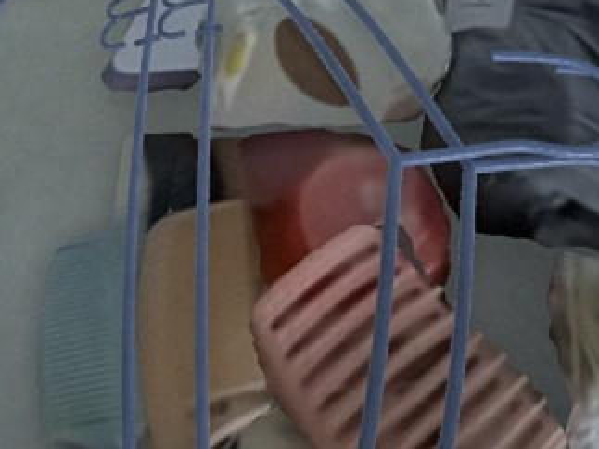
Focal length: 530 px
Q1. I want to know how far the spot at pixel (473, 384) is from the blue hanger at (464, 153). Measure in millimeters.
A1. 90 mm

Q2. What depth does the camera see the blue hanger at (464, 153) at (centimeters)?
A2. 20.3 cm

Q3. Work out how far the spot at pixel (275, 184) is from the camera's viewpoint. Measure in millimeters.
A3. 226 mm

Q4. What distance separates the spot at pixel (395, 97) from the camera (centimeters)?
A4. 25.5 cm

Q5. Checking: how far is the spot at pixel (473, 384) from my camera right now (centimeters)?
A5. 17.4 cm

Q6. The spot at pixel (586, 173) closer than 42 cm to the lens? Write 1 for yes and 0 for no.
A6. 1

